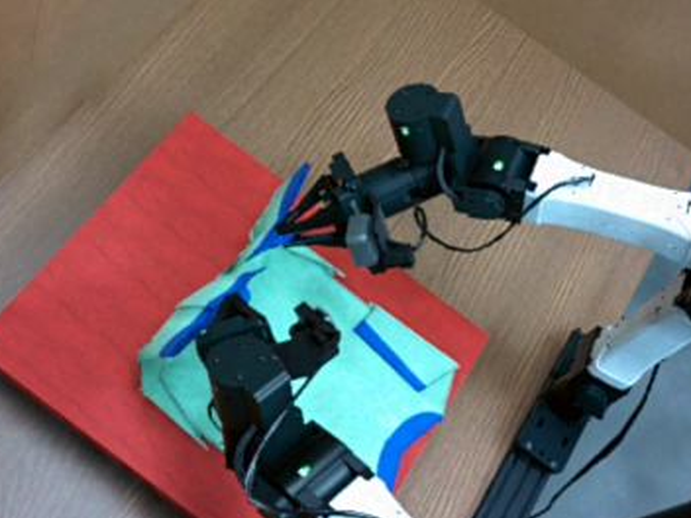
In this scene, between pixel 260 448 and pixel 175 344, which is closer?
pixel 260 448

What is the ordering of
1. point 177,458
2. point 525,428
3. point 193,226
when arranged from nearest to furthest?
point 177,458
point 193,226
point 525,428

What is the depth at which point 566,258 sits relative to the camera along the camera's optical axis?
151.4 centimetres

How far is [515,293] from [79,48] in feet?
2.26

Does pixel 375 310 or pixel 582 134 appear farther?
pixel 582 134

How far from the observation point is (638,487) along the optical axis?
7.440 ft

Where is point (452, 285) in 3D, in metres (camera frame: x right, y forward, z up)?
(0.150, 1.426, -0.037)

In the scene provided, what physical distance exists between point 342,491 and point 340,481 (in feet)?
0.06

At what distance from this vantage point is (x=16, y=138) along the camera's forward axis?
120.5 centimetres

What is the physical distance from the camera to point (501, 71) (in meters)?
1.62

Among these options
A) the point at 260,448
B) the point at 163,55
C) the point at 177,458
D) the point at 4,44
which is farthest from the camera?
the point at 163,55

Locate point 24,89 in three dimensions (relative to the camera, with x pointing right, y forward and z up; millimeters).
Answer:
(-361, 1120, 191)

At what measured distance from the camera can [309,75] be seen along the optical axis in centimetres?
149.2

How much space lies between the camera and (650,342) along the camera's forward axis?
1.14m

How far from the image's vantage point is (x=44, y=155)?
50.99 inches

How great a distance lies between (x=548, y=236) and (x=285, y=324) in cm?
49.8

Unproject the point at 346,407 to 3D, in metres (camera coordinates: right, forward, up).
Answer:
(0.001, 1.194, -0.175)

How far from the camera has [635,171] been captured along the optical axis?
5.352 ft

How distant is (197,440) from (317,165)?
1.562 feet

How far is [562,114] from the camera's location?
162.9cm

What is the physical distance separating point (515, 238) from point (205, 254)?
19.86 inches

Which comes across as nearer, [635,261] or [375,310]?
[375,310]

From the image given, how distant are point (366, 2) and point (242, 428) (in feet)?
3.04
